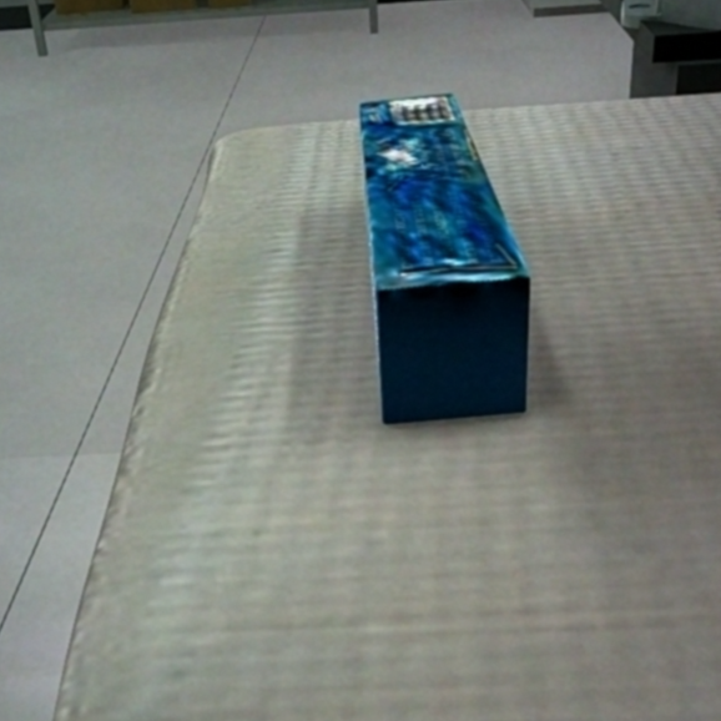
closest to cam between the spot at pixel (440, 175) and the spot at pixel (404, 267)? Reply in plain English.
The spot at pixel (440, 175) and the spot at pixel (404, 267) differ in depth, and the closer of them is the spot at pixel (404, 267).
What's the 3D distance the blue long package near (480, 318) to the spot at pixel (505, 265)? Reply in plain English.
Between the blue long package near (480, 318) and the spot at pixel (505, 265), the distance is 2.0cm.
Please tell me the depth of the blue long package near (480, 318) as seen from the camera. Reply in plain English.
Measured from the camera, the blue long package near (480, 318) is 36.0cm away.
